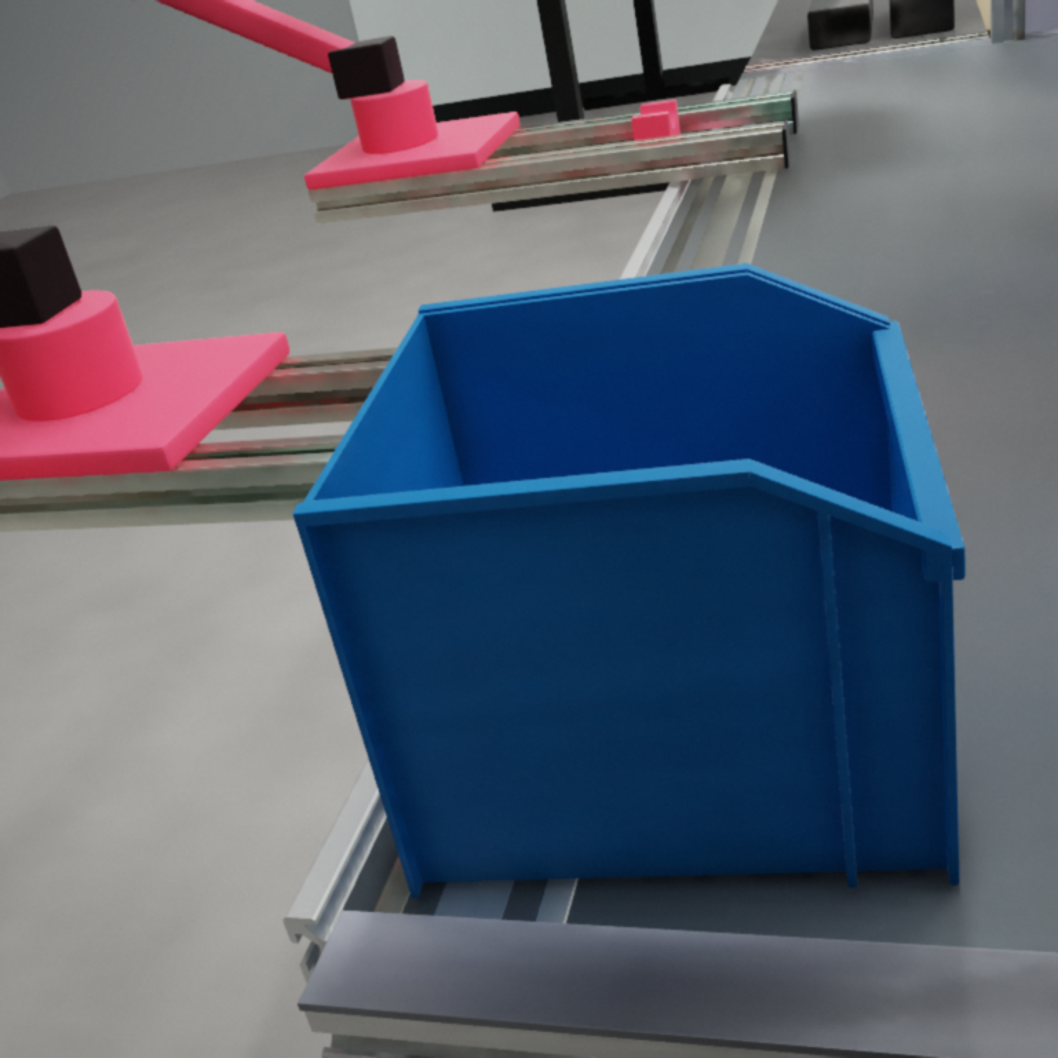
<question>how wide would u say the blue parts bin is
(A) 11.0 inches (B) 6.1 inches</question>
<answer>B</answer>
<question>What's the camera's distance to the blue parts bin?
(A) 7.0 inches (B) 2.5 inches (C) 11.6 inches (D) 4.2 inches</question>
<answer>C</answer>
